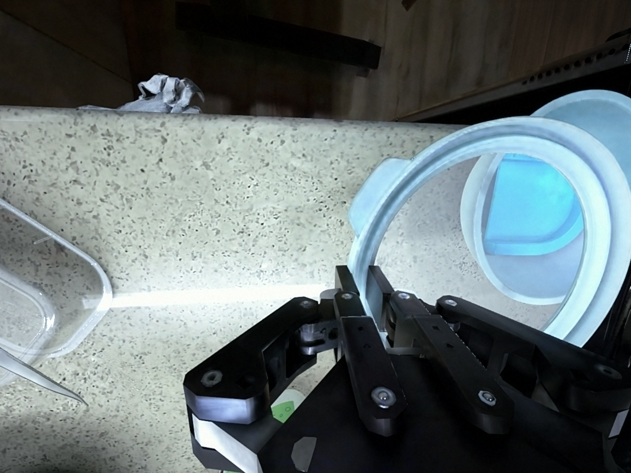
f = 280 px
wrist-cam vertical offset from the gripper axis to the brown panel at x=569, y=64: up by 7.4 inches
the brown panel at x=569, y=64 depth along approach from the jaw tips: 9.4 inches
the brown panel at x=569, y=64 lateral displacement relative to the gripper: right by 12.4 inches
